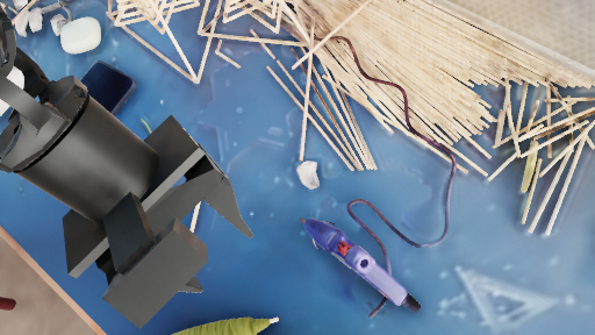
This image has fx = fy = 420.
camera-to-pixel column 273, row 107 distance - 0.564 m
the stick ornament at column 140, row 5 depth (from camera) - 0.553 m
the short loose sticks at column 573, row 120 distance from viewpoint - 0.486 m
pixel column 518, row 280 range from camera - 0.456 m
